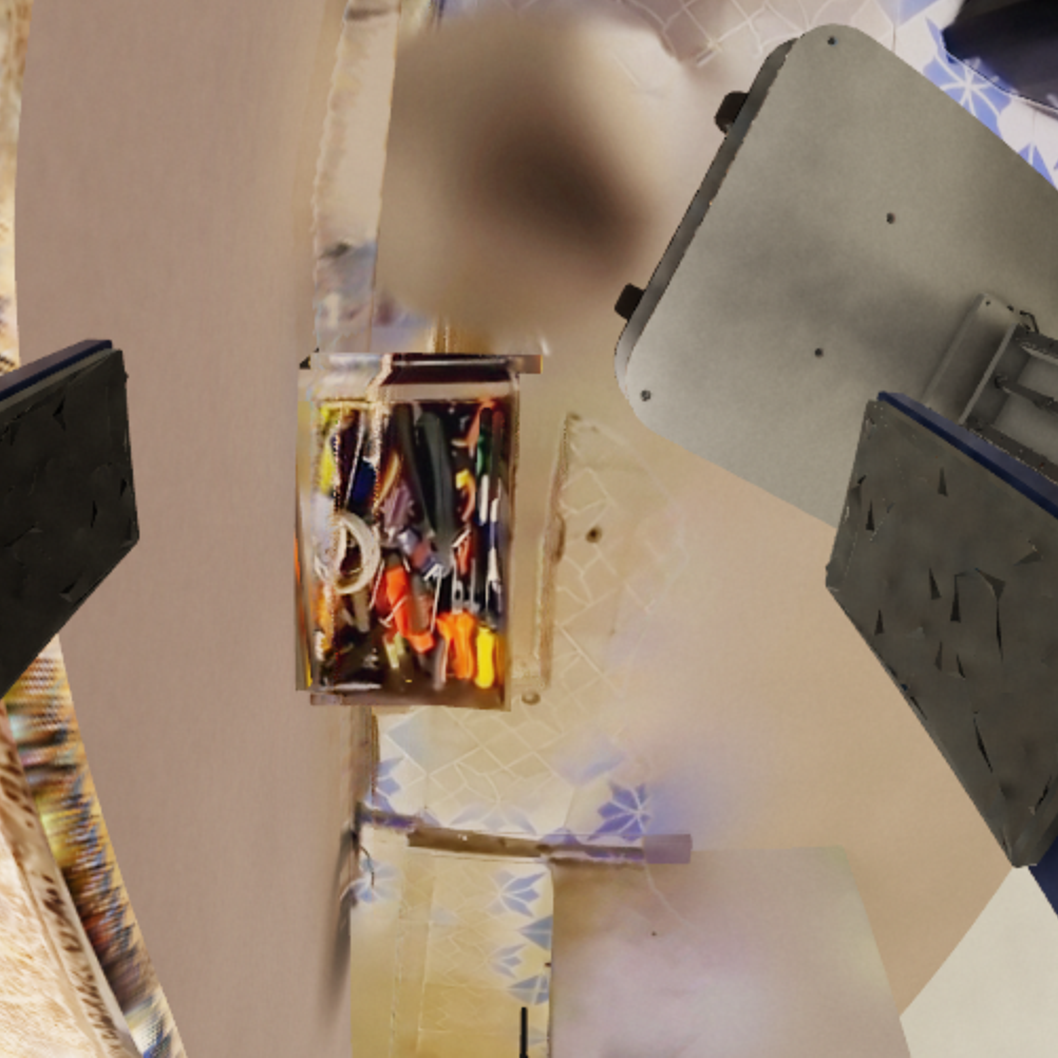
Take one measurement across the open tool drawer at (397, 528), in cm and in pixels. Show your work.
Physical size ~ 23.9 cm
Opposite edges: (295, 525), (517, 533)
Apparent size = sqrt((517 - 295)**2 + (533 - 525)**2) = 222 px
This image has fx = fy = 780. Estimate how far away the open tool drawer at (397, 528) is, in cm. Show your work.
Depth = focal length * physical size / apparent size = 780 * 23.9 / 222 = 84.0 cm
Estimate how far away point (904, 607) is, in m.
0.07
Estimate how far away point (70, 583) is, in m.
0.07
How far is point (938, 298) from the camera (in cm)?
77.9
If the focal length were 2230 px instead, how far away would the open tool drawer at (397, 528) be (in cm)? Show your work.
Depth = focal length * physical size / apparent size = 2230 * 23.9 / 222 = 240.1 cm
